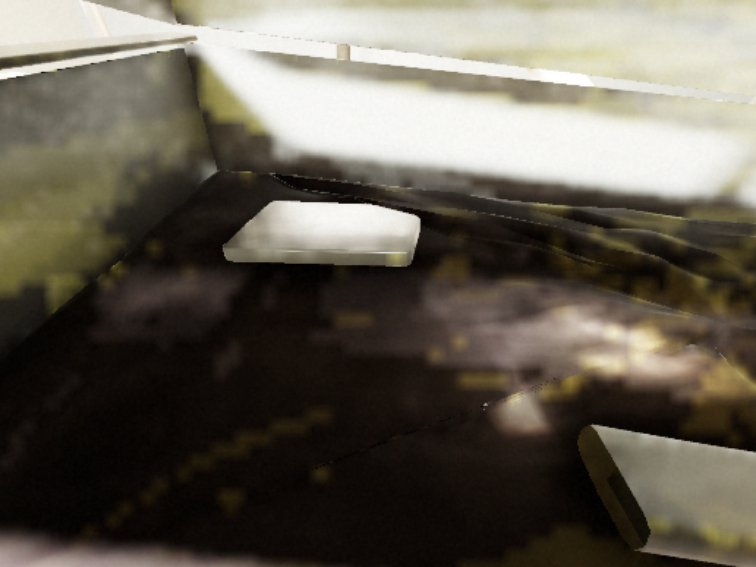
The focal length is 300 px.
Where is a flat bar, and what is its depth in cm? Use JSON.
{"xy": [740, 494], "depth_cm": 5.1}
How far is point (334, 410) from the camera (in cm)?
6.7
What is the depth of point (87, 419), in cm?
6.5
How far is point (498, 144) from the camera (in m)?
0.157
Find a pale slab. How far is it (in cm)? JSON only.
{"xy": [290, 235], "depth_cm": 10.0}
